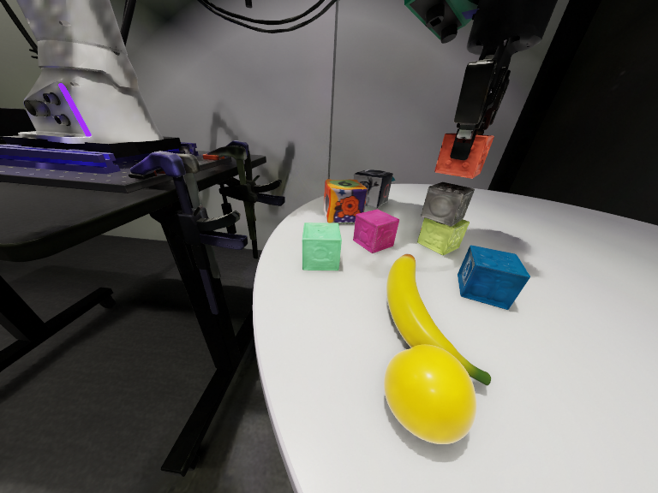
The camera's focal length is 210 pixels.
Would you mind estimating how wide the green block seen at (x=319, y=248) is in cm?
5.3 centimetres, roughly.
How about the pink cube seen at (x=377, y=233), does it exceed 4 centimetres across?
yep
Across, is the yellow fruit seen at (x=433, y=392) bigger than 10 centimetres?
nope
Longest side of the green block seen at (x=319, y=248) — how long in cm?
Approximately 7.4 centimetres.
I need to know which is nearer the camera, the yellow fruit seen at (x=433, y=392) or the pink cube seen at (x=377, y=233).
The closer one is the yellow fruit.
